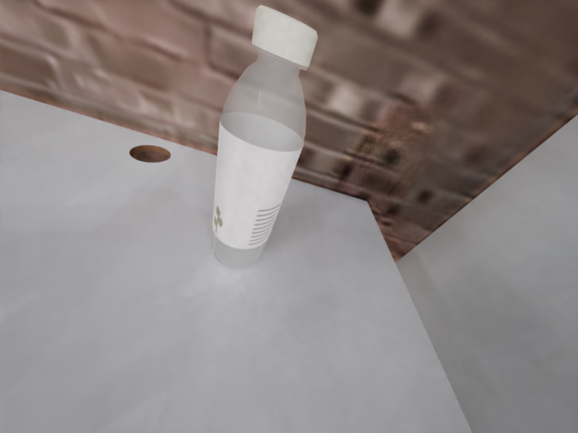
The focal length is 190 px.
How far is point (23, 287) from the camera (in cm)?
16.3
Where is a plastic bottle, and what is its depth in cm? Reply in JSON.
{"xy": [268, 139], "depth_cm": 12.7}
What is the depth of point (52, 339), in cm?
14.7
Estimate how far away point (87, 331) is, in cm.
15.6
